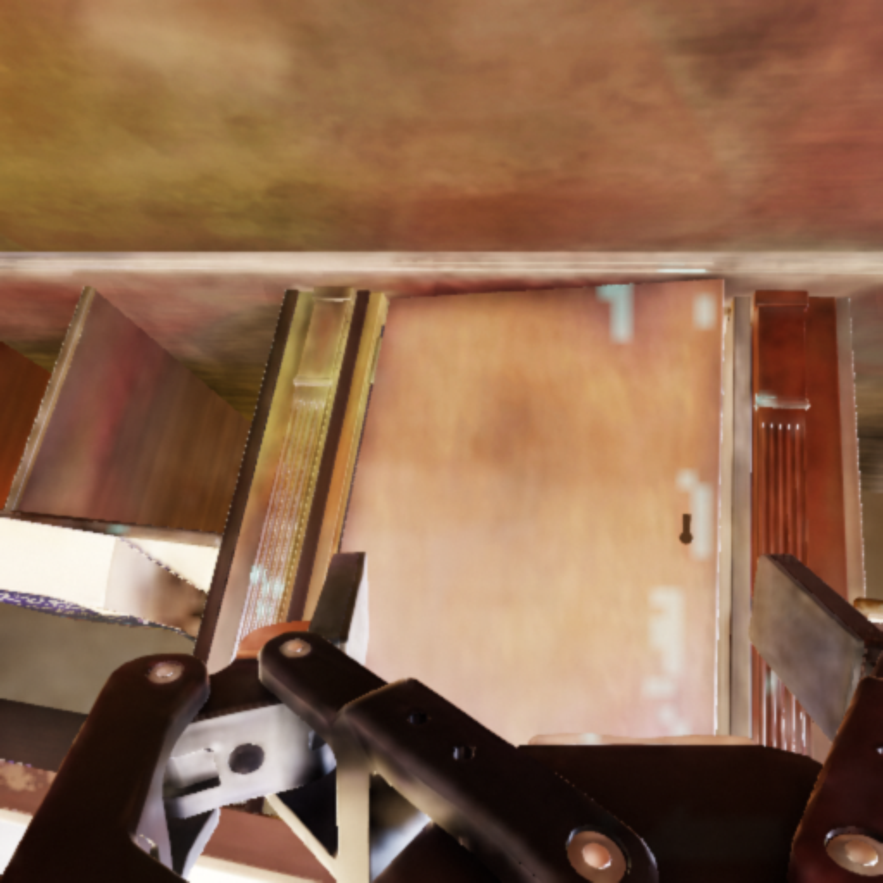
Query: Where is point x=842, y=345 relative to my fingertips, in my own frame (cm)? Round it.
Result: right by 14 centimeters, up by 3 centimeters, forward by 13 centimeters
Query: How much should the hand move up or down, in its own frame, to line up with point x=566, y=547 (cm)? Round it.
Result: down by 4 centimeters
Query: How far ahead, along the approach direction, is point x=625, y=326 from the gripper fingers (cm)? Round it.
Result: about 15 centimeters
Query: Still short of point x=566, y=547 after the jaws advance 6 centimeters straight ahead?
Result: yes
